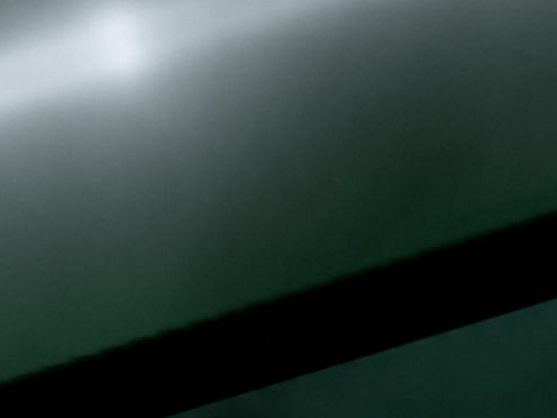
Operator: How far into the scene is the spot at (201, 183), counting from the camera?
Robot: In camera coordinates, the spot at (201, 183) has a depth of 4.7 in.
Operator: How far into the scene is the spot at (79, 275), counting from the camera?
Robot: In camera coordinates, the spot at (79, 275) has a depth of 4.8 in.
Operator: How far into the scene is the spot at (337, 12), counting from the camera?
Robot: In camera coordinates, the spot at (337, 12) has a depth of 4.5 in.
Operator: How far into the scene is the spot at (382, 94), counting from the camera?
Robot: In camera coordinates, the spot at (382, 94) has a depth of 4.7 in.
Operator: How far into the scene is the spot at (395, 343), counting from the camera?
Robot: In camera coordinates, the spot at (395, 343) has a depth of 4.5 in.
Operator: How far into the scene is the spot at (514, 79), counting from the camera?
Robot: In camera coordinates, the spot at (514, 79) has a depth of 4.7 in.
